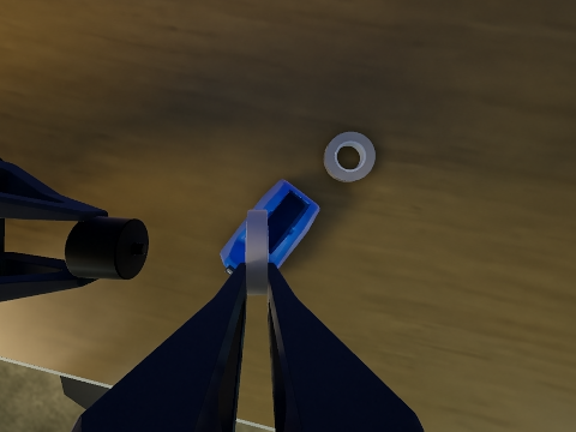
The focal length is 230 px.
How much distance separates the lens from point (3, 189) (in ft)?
0.307

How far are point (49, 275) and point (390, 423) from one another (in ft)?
0.375

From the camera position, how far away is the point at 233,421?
73 millimetres

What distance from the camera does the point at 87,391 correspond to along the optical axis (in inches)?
29.54

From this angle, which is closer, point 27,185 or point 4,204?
point 4,204

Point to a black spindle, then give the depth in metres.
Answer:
[108,235], 0.075 metres

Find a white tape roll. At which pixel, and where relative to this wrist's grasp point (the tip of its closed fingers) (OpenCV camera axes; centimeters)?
(253, 249), offset (0.0, -1.3, -0.8)

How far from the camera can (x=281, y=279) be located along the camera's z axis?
88 mm

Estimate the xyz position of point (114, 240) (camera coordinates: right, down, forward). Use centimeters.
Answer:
(-6.3, 0.9, 7.5)

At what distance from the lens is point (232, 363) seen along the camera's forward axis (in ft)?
0.269

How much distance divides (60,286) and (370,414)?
4.07 inches

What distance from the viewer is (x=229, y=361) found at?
0.270ft

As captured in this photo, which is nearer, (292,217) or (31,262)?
(31,262)

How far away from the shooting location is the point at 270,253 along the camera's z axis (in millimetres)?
211

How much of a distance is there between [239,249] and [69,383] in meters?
1.095

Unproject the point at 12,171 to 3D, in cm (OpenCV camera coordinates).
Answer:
(-13.3, -2.2, 9.6)

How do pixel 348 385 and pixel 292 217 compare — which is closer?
pixel 348 385

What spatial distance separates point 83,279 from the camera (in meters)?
0.079

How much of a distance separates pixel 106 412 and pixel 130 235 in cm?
6.4
